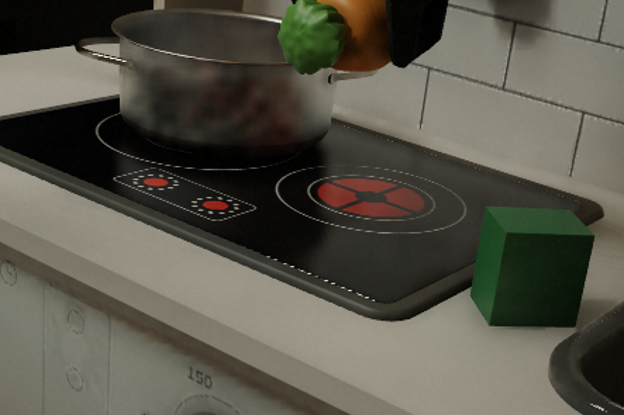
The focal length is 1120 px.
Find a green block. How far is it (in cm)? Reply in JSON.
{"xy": [530, 256], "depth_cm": 41.6}
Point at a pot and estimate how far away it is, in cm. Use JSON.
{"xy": [182, 93], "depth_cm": 53.9}
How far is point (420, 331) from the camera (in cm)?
41.5
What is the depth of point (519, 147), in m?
0.62
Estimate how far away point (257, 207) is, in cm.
50.4
